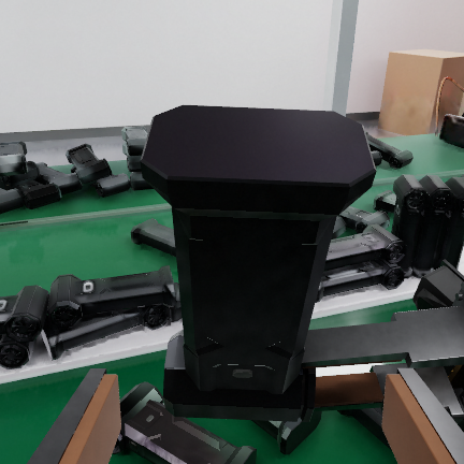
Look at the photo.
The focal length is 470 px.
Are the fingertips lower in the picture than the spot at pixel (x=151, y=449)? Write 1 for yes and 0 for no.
0.
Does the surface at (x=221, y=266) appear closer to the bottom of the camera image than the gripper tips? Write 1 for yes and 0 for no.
0.
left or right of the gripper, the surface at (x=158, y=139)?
Left.
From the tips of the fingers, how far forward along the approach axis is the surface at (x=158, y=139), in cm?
3.3 centimetres.
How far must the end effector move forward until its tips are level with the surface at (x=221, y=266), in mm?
41 millimetres.
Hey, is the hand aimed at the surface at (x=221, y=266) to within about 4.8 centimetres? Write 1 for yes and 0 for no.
1
